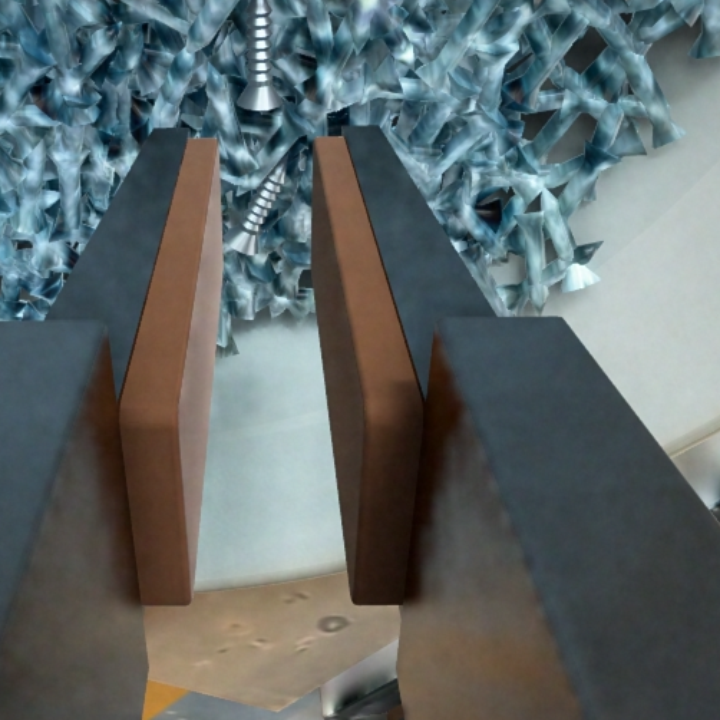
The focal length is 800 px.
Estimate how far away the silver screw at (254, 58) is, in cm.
8.2
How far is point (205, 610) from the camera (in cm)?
18.8
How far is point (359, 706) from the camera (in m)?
0.214
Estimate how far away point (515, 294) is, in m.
0.103
